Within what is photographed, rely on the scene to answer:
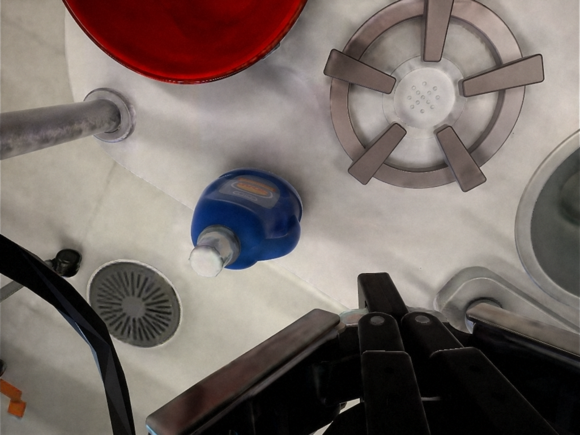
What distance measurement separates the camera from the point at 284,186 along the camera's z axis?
12.01 inches

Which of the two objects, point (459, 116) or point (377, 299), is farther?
point (459, 116)

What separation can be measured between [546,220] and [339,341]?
31.9cm

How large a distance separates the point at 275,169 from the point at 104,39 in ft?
0.481

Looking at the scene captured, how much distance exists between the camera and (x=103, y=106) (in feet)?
1.004

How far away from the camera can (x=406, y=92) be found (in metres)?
0.278

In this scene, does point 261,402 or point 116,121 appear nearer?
point 261,402

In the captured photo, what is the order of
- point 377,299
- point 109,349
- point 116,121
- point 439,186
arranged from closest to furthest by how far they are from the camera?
point 109,349, point 377,299, point 439,186, point 116,121

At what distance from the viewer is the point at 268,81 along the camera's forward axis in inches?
11.95

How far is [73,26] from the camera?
1.026 ft

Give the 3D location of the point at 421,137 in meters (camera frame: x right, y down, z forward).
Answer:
(0.093, -0.057, 0.287)

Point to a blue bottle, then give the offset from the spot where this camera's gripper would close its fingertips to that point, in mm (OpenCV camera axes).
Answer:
[274, 220], offset (-45, -30, 101)

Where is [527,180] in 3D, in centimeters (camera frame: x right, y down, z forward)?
(17.5, -2.7, 29.8)

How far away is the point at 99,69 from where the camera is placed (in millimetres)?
321

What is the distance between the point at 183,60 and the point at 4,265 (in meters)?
0.215

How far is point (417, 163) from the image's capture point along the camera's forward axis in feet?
0.993

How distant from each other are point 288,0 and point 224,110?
104mm

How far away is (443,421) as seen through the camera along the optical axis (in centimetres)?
8.6
